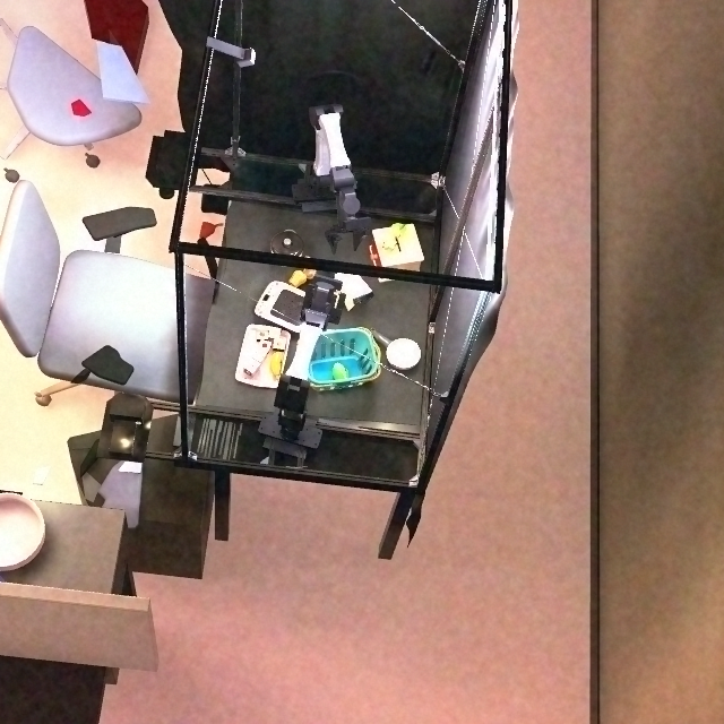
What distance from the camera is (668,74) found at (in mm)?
4680

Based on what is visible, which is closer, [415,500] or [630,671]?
[630,671]

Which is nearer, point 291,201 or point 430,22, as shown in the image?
point 430,22

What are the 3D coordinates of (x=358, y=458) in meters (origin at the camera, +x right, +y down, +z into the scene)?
(-0.013, 0.312, 4.183)

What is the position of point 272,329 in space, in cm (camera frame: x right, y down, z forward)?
(-30.0, -10.8, 433.0)

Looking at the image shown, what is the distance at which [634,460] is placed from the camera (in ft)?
14.785

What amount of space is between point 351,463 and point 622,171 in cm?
184.1

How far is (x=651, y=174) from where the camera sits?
4.747m

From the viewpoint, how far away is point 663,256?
444.9 cm

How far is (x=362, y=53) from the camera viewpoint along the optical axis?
4.156 metres

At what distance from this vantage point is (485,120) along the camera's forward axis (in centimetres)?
371.2

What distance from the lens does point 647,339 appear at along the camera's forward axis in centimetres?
452.1

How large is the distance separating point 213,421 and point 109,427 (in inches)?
13.01

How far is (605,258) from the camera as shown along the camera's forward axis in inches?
208.85

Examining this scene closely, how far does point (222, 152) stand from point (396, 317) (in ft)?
2.925

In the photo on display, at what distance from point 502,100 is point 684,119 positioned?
4.440ft

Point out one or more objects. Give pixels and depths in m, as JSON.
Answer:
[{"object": "white frying pan", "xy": [411, 354], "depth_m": 4.369}, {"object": "pink plate", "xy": [258, 380], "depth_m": 4.270}]
